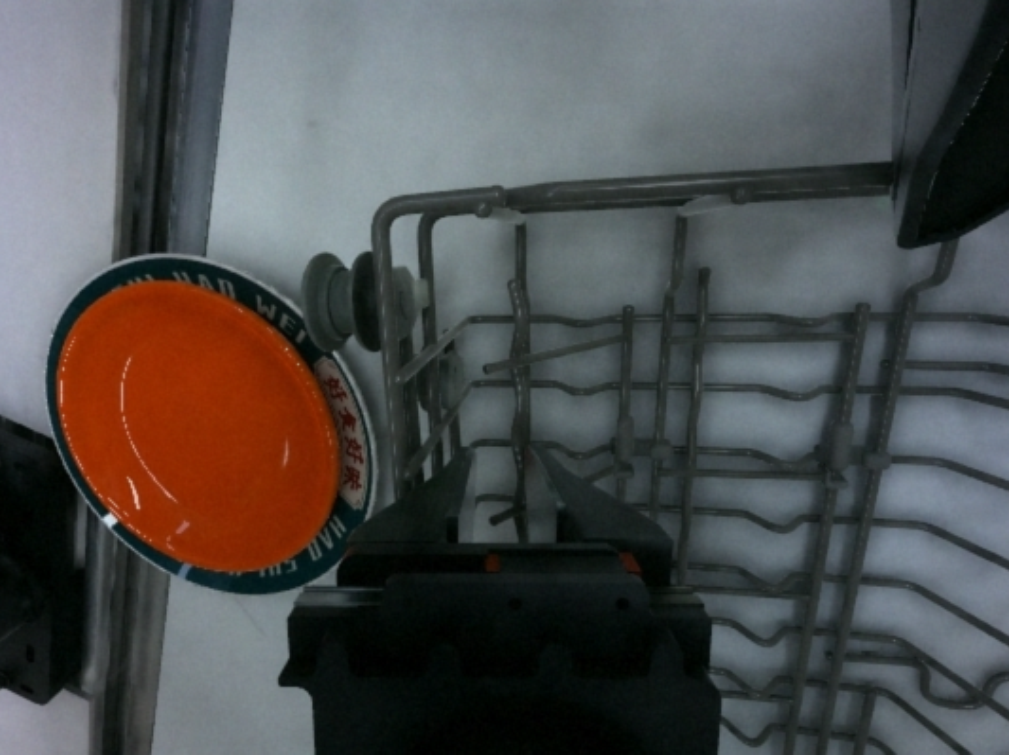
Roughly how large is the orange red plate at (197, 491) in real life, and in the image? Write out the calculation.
Real size ≈ 15.1 cm
Opposite edges: (84, 312), (312, 540)
Apparent size = √((312 - 84)² + (540 - 312)²) = 322 px
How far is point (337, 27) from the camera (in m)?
0.20
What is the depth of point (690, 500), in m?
0.22
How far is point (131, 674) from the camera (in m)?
0.37
